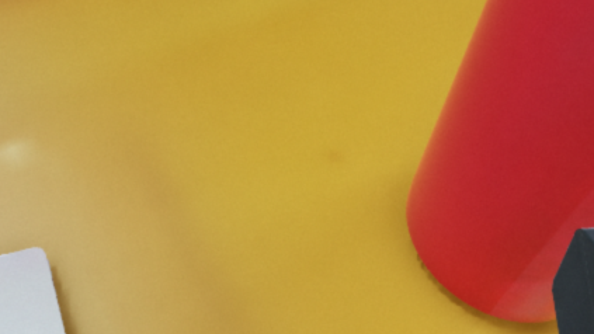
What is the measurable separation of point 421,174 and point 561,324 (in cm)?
13.9

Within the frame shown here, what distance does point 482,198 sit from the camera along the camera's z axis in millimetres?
214

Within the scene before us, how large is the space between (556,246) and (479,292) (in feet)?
0.129

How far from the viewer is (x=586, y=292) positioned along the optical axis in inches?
4.05

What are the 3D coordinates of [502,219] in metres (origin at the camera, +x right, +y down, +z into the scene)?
(0.058, 0.015, 0.213)

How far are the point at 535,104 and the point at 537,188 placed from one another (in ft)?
0.086

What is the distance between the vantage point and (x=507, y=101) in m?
0.190

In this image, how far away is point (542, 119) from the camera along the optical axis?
0.182m

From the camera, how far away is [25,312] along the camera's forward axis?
0.217 metres

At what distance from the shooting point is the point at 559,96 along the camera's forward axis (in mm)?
175

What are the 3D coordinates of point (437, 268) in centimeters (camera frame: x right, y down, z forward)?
(4.7, 3.4, 25.1)

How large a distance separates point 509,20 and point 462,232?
0.238 feet

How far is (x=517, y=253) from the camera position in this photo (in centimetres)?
21.9

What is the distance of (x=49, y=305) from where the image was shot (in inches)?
8.62

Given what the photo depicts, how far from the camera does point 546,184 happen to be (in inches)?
7.65

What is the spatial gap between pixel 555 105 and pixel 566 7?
25mm

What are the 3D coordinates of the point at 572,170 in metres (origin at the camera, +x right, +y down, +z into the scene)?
(0.068, 0.001, 0.187)
